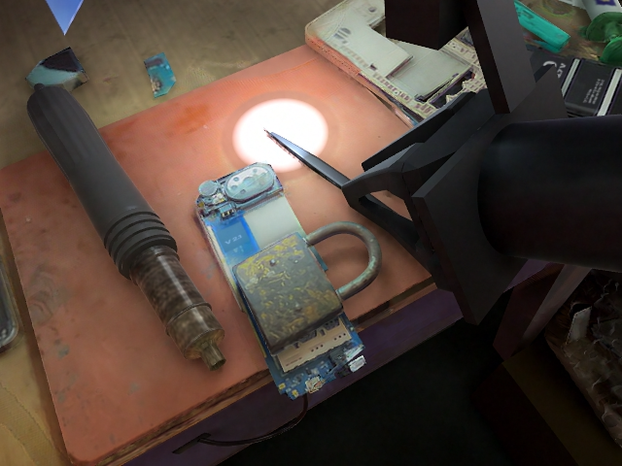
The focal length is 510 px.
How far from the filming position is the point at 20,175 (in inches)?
12.69

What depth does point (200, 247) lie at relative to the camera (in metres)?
0.289

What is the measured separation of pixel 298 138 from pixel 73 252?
15.1 centimetres

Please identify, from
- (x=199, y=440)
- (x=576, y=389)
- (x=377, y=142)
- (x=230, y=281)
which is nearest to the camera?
(x=230, y=281)

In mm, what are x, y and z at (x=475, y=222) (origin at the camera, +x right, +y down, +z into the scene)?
(65, -4, 202)

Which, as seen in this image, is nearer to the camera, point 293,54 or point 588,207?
point 588,207

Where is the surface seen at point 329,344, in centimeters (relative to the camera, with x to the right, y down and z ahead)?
(0.9, 5.5, 25.2)

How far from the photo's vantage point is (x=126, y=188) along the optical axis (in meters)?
0.279

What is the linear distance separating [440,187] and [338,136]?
147 mm

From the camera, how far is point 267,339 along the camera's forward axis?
0.240 m

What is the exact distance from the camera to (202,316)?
24.2cm

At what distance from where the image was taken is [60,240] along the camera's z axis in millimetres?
296

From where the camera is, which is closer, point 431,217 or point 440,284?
point 431,217

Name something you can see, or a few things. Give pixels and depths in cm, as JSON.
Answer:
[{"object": "dark grey tool handle", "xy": [93, 174], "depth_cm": 28.1}, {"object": "dark grey tweezers", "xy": [326, 172], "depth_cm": 30.4}, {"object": "teal toothbrush", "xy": [554, 39], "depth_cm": 34.3}, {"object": "weathered padlock", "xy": [304, 305], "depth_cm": 24.6}]

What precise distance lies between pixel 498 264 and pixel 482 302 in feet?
0.058

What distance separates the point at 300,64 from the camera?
35.8cm

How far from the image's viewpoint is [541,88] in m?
0.221

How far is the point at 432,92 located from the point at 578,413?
1.846 ft
